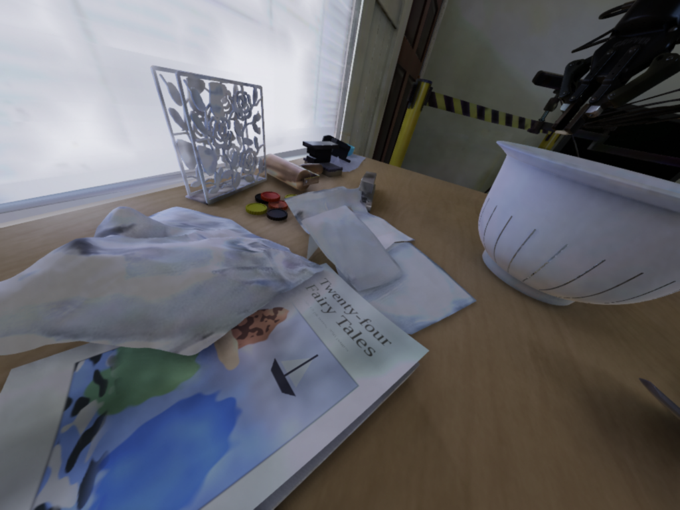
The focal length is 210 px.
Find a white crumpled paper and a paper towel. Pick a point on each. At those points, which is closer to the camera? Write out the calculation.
White crumpled paper: pixel (103, 287), depth ≈ 11.9 cm
Paper towel: pixel (342, 244), depth ≈ 24.0 cm
Comparison: 11.9 < 24.0
Answer: white crumpled paper
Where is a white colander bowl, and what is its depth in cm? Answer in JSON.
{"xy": [529, 216], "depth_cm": 22.8}
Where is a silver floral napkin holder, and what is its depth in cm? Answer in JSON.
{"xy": [219, 95], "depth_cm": 28.0}
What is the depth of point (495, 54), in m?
1.526
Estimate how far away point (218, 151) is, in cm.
34.8
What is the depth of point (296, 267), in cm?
19.7
